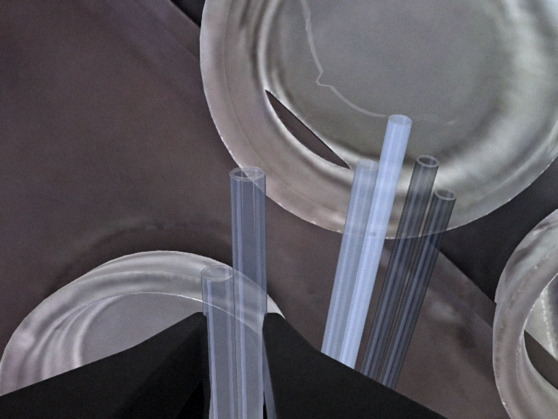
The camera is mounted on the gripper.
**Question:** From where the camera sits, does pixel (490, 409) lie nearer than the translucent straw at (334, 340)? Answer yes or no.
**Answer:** no

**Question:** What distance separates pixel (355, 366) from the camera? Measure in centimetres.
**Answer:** About 24.8 centimetres from the camera.

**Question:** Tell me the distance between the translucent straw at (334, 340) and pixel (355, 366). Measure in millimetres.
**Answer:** Around 45 millimetres, point to point.

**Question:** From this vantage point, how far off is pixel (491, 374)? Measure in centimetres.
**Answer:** Roughly 24.9 centimetres.

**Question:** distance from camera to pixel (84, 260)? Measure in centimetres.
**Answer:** Its depth is about 23.2 centimetres.

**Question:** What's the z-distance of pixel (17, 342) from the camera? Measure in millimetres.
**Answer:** Roughly 206 millimetres from the viewpoint.

